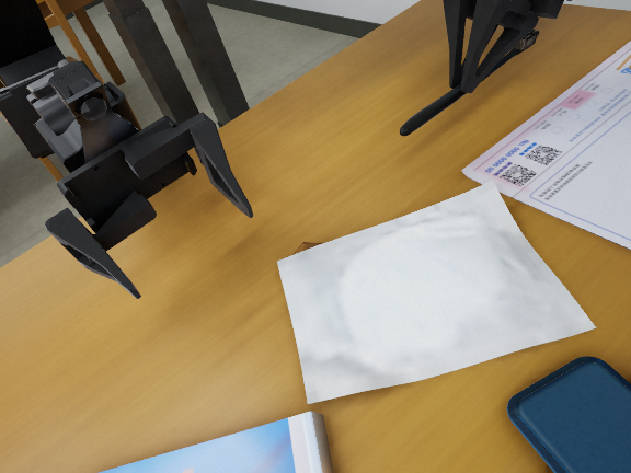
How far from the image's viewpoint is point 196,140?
0.37m

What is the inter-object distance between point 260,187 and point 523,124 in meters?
0.27

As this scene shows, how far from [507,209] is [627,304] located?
10.5 cm

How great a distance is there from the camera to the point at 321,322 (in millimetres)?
360

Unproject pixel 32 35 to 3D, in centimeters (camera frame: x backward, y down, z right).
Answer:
(-62.7, -26.6, -37.4)

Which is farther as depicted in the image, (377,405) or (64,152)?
(64,152)

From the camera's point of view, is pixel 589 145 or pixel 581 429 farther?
pixel 589 145

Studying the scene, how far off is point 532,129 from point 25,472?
50.7cm

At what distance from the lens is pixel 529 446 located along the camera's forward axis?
0.895 ft

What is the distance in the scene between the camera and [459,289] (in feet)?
1.15

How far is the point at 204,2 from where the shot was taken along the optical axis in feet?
2.61

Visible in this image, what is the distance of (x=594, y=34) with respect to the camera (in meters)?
0.55

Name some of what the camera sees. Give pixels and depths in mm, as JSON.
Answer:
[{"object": "white packet", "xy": [406, 304], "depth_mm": 350}]

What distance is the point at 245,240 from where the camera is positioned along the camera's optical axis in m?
0.46

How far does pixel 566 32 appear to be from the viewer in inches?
22.34

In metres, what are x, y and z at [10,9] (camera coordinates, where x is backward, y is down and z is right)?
(-0.580, -0.278, -0.374)

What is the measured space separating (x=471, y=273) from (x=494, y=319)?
1.62 inches

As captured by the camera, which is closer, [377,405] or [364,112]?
[377,405]
